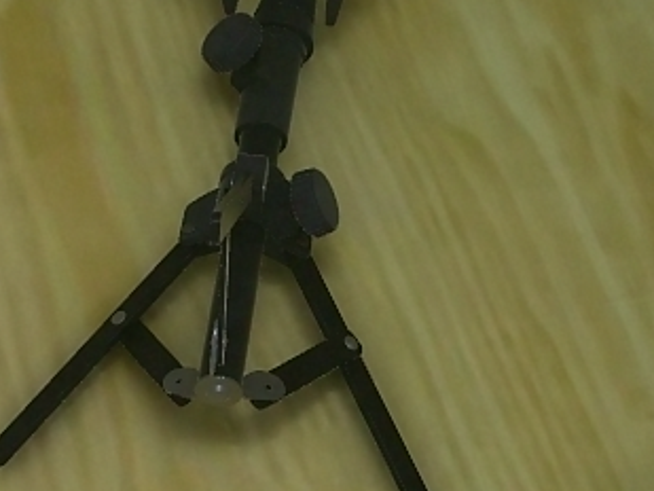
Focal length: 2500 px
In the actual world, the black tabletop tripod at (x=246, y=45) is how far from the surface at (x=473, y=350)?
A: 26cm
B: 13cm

B

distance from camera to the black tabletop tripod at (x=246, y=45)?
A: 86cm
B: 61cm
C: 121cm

A

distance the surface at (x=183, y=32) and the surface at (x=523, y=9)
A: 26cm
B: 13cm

B

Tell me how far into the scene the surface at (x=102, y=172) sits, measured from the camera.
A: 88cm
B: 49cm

A

